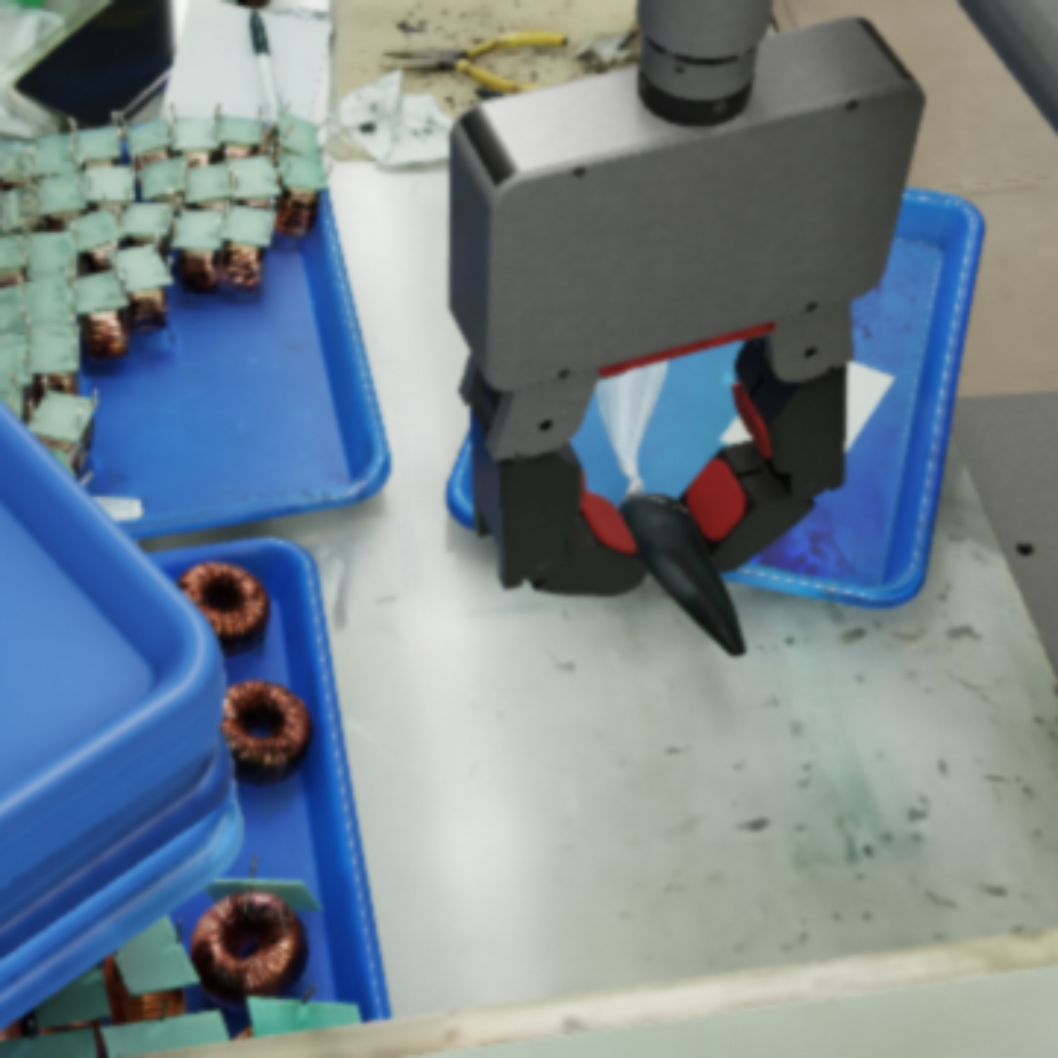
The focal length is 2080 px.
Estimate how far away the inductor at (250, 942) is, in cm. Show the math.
Actual span ~ 5.7 cm
Edge pixels: (232, 1010), (267, 881)
Span in pixels = sqrt((267 - 232)**2 + (1010 - 881)**2) = 134 px
Distance = focal length * actual span / span in pixels = 2080 * 5.7 / 134 = 88.5 cm
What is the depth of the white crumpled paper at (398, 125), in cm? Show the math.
Actual span ~ 5.5 cm
Edge pixels: (368, 152), (431, 97)
Span in pixels = sqrt((431 - 368)**2 + (152 - 97)**2) = 84 px
Distance = focal length * actual span / span in pixels = 2080 * 5.5 / 84 = 136.2 cm
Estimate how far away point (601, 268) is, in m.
0.79
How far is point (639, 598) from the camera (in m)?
1.07
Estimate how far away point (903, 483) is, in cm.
111.2
